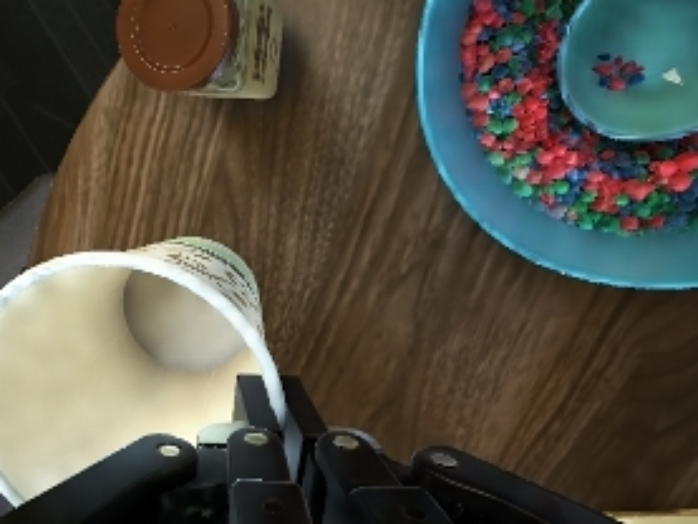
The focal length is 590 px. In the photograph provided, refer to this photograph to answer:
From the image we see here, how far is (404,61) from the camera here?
314 millimetres

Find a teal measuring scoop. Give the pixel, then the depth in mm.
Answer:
(658,28), 271 mm

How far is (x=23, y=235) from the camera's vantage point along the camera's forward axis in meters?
1.008

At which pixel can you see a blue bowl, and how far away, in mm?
(648, 260), 272 mm

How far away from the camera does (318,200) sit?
32.9 cm

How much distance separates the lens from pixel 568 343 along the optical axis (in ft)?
1.104

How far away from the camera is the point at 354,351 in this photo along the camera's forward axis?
344 mm

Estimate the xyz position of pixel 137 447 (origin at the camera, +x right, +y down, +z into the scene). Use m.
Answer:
(-0.042, 0.037, 0.106)

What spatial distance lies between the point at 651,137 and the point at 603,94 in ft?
0.100

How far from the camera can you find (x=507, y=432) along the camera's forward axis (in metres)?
0.348

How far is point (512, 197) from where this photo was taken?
0.936 ft

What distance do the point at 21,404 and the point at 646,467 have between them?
313mm

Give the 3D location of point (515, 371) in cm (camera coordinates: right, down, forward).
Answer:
(7.8, 6.0, 34.1)

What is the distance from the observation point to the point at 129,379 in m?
0.222

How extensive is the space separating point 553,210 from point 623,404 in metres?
0.119
